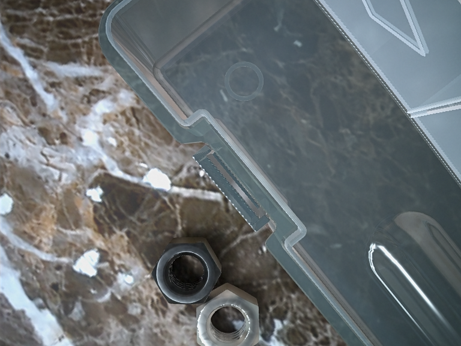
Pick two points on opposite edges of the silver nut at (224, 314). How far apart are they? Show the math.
Real span ≈ 2.1 cm
Edges: (196, 314), (258, 314)
Span in pixels = 258 − 196 = 62 px
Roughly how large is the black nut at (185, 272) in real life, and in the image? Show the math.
Real span ≈ 2.5 cm
Edges: (169, 303), (205, 238)
Span in pixels = √((205 − 169)² + (303 − 238)²) = 74 px
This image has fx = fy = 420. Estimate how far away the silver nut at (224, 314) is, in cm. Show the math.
Distance from the camera = focal length × real span / span in pixels = 420 × 2.1 / 62 = 14.2 cm
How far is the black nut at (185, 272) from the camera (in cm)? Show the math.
Distance from the camera = focal length × real span / span in pixels = 420 × 2.5 / 74 = 14.2 cm
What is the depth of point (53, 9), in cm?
15.0
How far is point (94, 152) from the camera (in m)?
0.151
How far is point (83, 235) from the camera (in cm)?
15.2
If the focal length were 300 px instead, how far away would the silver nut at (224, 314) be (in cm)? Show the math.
Distance from the camera = focal length × real span / span in pixels = 300 × 2.1 / 62 = 10.2 cm
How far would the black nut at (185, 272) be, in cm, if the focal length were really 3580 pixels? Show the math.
Distance from the camera = focal length × real span / span in pixels = 3580 × 2.5 / 74 = 120.9 cm
